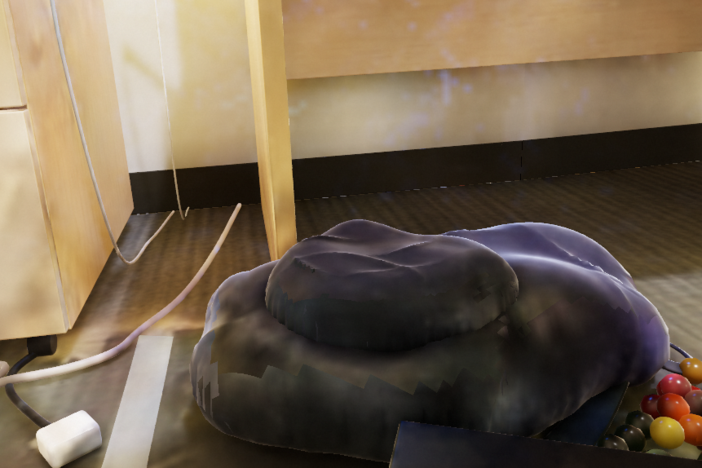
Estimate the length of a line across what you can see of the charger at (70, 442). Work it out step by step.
True size ≈ 4.5 cm
Opposite edges: (59, 420), (78, 457)
Apparent size = √((78 - 59)² + (457 - 420)²) = 42 px
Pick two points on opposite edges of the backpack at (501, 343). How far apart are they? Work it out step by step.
True size ≈ 47.7 cm
Opposite edges: (201, 338), (677, 346)
Apparent size = √((677 - 201)² + (346 - 338)²) = 476 px
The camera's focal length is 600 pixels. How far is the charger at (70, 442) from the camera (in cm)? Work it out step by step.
Depth = focal length · true size / apparent size = 600 · 4.5 / 42 = 64.3 cm
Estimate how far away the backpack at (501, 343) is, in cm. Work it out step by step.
Depth = focal length · true size / apparent size = 600 · 47.7 / 476 = 60.1 cm
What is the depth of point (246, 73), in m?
1.349
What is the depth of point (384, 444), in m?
0.526
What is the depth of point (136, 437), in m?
0.634
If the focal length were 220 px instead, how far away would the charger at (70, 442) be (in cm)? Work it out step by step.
Depth = focal length · true size / apparent size = 220 · 4.5 / 42 = 23.6 cm
